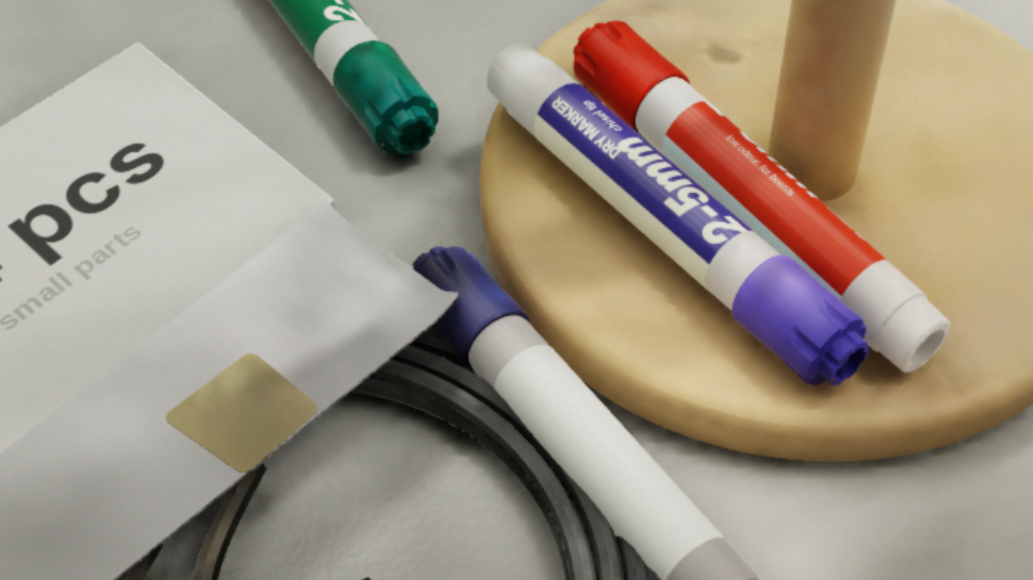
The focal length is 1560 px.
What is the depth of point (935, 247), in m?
0.379
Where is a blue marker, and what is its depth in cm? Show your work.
Position in the image: (659, 203)
Edge pixels: (602, 196), (649, 142)
Span in pixels = √((649 − 602)² + (196 − 142)²) = 72 px
Physical span ≈ 1.7 cm
Distance from the camera = focal length × physical span / span in pixels = 1560 × 1.7 / 72 = 36.8 cm
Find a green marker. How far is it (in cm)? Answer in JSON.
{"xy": [330, 41], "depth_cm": 40.6}
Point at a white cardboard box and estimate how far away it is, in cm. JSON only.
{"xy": [71, 335], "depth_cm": 32.8}
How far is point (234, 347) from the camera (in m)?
0.332
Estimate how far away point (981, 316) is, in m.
0.367
